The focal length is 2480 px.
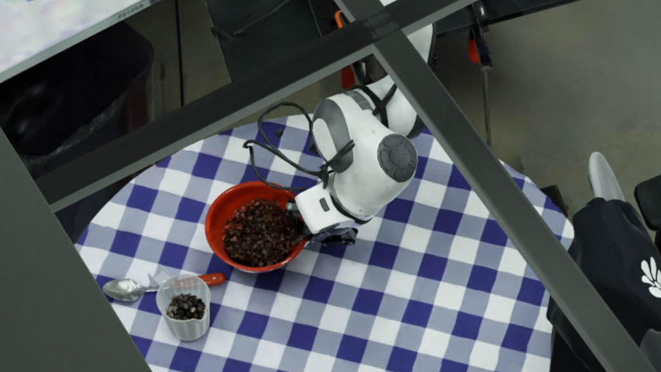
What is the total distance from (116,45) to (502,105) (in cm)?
81.0

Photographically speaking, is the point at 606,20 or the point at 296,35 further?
the point at 606,20

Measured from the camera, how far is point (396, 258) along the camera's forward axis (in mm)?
3937

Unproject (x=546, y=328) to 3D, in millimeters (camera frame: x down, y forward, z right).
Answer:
(223, 3861, 337)

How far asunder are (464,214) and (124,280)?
0.55m

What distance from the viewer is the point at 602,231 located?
3524 millimetres

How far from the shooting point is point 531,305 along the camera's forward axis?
3.88m

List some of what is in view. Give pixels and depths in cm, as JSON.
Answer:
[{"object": "clear measuring cup", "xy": [177, 327], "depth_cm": 382.3}, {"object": "red bowl", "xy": [220, 213], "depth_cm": 392.3}, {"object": "red handled spoon", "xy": [113, 287], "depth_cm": 391.1}]

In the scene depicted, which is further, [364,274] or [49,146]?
[49,146]

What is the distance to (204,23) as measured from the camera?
5.10 m

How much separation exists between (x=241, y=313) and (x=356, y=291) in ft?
0.61

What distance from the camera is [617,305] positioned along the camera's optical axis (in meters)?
3.49

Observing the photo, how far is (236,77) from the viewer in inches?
155.97

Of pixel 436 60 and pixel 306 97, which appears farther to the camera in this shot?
pixel 306 97

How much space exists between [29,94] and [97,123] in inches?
10.25

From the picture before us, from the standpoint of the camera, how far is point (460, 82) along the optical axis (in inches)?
197.01

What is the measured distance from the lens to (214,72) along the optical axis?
16.517 feet

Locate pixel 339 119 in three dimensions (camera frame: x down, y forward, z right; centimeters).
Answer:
(-9.8, 363.6, 1.4)
